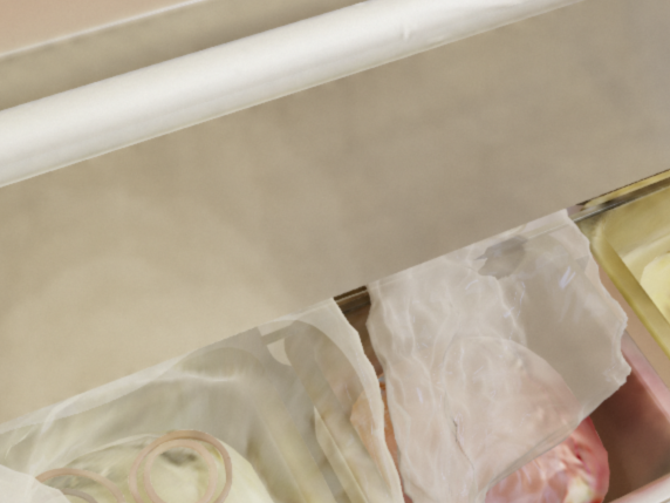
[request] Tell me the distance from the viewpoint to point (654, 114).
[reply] 35.4 cm
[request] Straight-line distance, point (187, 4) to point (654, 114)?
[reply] 18.0 cm
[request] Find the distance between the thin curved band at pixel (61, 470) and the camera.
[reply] 49.3 cm
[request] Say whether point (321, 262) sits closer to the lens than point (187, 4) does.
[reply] No
